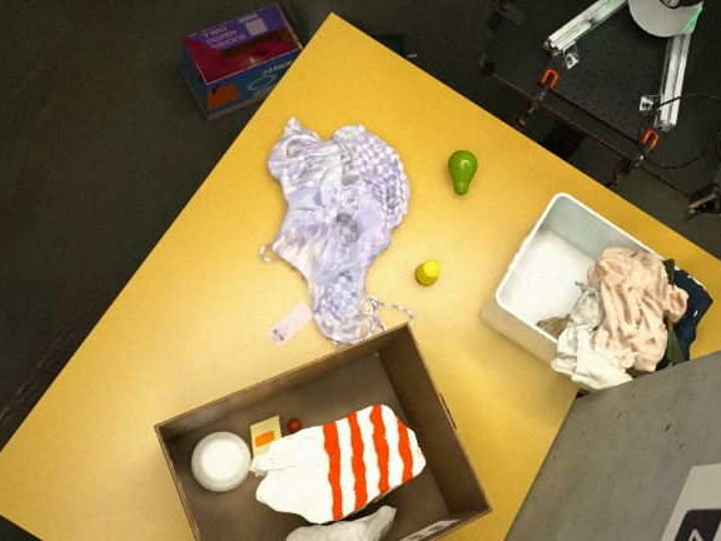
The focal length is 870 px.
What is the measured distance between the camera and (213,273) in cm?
178.7

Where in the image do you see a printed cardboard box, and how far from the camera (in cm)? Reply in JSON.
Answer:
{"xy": [250, 33], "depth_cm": 252.1}

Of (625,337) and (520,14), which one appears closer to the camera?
(625,337)

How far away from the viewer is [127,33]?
271.8cm

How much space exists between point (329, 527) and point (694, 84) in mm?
1320

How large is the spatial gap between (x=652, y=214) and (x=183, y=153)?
5.008 ft

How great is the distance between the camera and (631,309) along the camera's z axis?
169.6 centimetres

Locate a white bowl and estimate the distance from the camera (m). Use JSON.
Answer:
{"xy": [219, 450], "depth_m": 1.629}

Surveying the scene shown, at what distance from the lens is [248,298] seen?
5.852ft

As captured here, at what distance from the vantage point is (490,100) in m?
2.860

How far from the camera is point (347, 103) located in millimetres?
1940

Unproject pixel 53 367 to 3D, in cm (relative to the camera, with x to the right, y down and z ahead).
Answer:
(-83.6, 26.5, 241.4)

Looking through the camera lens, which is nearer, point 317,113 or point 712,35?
point 317,113

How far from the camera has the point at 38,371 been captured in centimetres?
240.5

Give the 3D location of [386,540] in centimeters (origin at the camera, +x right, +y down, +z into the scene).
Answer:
(5.0, 52.6, 169.0)

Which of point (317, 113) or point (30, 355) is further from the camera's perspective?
point (30, 355)

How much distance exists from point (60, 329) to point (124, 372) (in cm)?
82.7

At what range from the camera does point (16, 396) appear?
2.379 metres

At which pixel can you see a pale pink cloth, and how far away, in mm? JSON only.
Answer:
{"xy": [650, 296], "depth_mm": 1711}

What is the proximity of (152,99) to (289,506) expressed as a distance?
1.582 metres

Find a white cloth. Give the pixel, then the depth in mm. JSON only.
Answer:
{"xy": [587, 308], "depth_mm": 1727}
